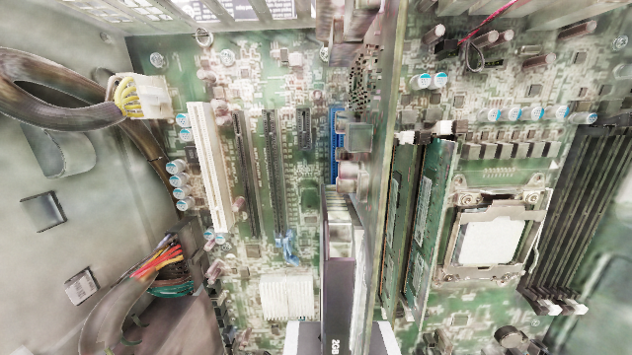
- how far is it pixel [259, 208] to the gpu located at [368, 32]
Use millimetres. Tell me briefly.
- Estimated: 123 mm.
- Give me the depth of the silver cpu chip located at [493, 238]. Use millimetres. Tell me briefly.
- 142 mm or so.
- Less than 300 mm between the lens and the green memory stick located at [424, 233]? (yes/no)
- yes
